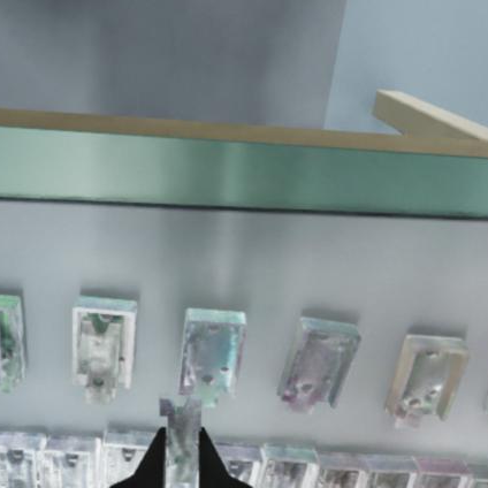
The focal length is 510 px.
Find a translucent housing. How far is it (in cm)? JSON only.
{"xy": [198, 353], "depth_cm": 16.6}
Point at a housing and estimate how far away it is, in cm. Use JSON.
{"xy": [317, 357], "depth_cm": 16.7}
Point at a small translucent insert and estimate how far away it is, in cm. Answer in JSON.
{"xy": [185, 425], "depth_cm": 14.5}
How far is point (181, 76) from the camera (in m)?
0.807
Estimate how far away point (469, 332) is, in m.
0.166
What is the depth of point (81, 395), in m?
0.176
